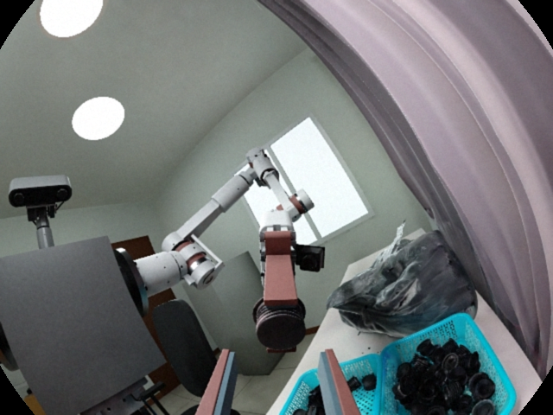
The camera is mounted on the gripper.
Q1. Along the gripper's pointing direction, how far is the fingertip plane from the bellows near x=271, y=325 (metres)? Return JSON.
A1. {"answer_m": 0.014}

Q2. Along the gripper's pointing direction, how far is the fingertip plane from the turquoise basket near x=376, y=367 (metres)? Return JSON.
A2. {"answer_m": 0.215}

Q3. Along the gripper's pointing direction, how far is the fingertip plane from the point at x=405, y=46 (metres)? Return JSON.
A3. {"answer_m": 0.118}

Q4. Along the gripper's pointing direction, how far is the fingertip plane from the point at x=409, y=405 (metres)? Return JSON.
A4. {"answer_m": 0.075}

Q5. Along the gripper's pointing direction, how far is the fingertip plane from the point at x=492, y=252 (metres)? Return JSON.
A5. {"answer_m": 0.089}

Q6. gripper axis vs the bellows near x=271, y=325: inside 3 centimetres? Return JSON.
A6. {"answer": true}

